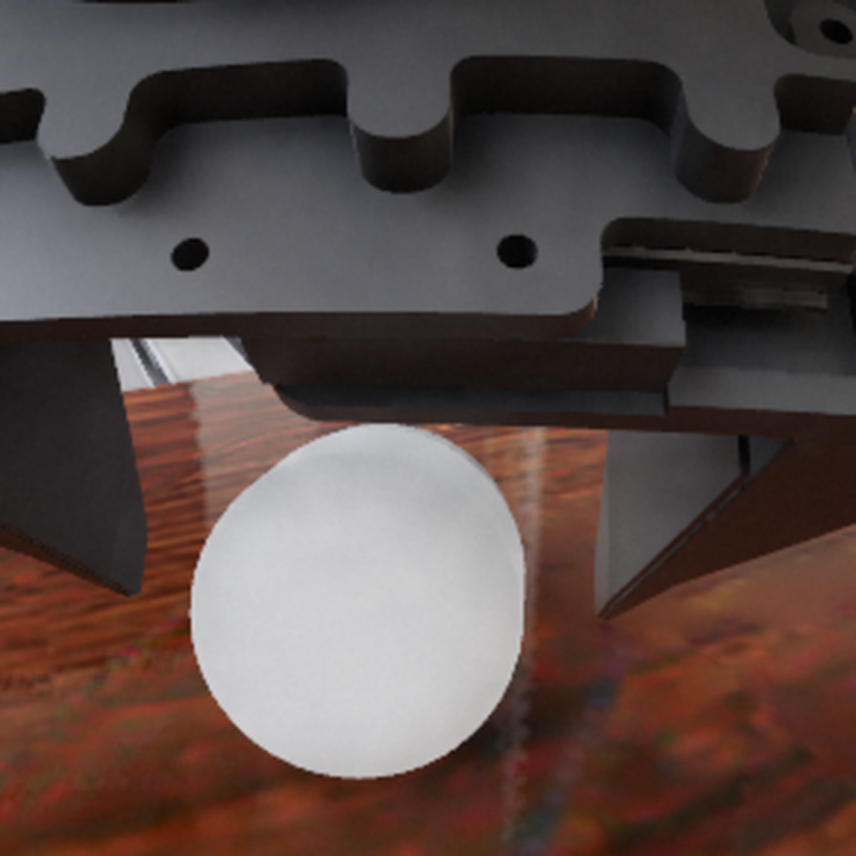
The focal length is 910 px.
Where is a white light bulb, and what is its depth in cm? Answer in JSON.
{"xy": [380, 672], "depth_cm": 10.9}
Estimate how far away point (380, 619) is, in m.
0.108
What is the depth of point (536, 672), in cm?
16.4
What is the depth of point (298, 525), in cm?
11.0
